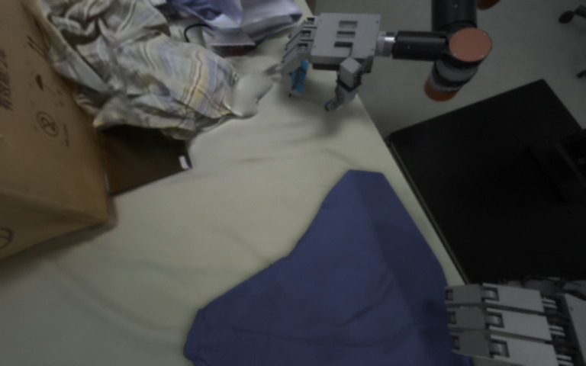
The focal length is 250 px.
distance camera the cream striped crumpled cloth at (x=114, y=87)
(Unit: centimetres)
50 centimetres
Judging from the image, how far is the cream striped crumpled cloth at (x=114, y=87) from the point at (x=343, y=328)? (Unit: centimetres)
64 centimetres
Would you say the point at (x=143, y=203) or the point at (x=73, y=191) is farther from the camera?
The point at (x=143, y=203)
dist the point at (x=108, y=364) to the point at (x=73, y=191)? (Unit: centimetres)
30 centimetres
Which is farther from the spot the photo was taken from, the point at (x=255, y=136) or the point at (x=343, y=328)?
The point at (x=255, y=136)
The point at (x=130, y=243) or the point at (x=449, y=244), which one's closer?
The point at (x=130, y=243)
